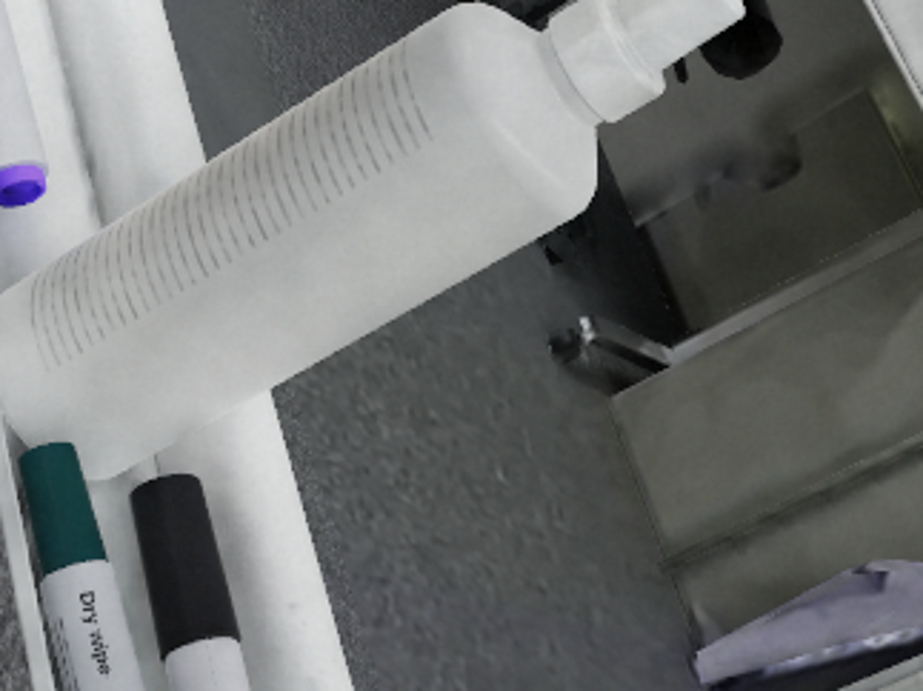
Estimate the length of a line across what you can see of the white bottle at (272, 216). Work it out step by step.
Real size: about 5.1 cm
Edges: (231, 147), (348, 344)
Apparent size = sqrt((348 - 231)^2 + (344 - 147)^2) = 229 px
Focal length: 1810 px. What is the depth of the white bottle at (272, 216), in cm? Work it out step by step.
Depth = focal length * real size / apparent size = 1810 * 5.1 / 229 = 40.3 cm
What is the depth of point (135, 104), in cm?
51.4
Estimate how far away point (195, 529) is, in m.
0.43
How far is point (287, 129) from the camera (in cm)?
39.6
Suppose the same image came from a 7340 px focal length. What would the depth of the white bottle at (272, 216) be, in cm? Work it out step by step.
Depth = focal length * real size / apparent size = 7340 * 5.1 / 229 = 163.5 cm
